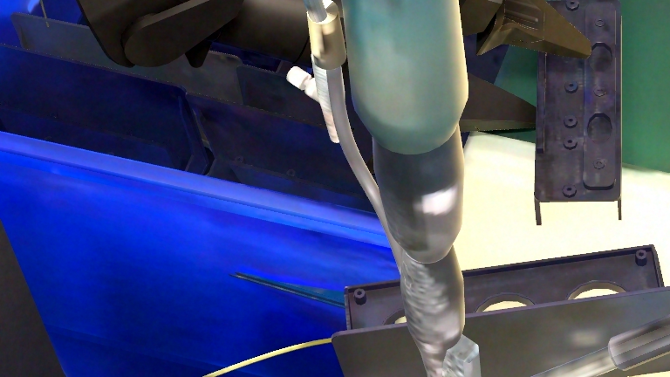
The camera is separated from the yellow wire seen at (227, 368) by 1.3 m.
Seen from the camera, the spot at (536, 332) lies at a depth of 1.2 m.
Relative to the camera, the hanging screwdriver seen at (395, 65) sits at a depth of 0.8 m.
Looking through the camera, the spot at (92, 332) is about 1.8 m away.
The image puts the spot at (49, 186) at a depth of 1.6 m.
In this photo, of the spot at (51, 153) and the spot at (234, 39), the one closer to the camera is the spot at (234, 39).
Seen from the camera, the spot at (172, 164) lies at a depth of 1.7 m.
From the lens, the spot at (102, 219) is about 1.6 m away.
